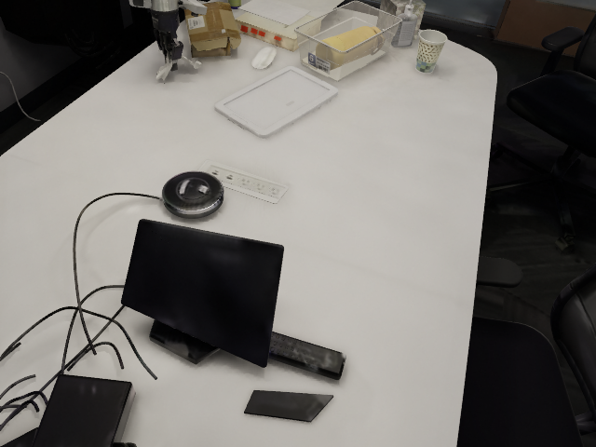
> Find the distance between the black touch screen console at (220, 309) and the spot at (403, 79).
Approx. 1.06 m.
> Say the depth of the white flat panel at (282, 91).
Approx. 1.48 m.
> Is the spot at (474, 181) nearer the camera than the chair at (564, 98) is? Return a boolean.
True
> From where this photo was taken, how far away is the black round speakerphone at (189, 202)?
Approx. 1.11 m.
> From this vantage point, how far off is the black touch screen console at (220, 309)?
Approx. 0.86 m.
